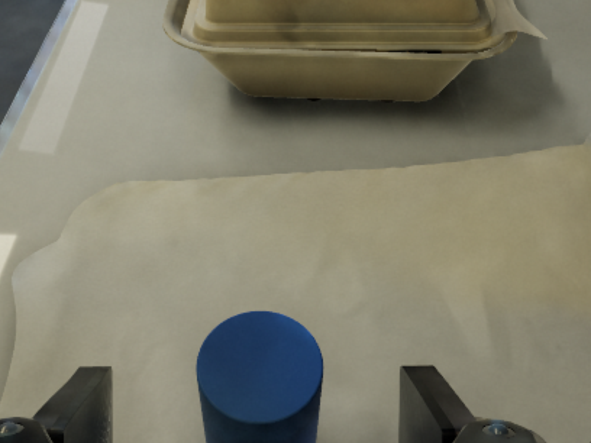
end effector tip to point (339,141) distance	6 inches.
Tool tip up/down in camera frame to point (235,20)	Up.
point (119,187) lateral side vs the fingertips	Left.
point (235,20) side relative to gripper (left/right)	Left.
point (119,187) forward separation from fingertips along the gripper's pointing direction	5 inches.
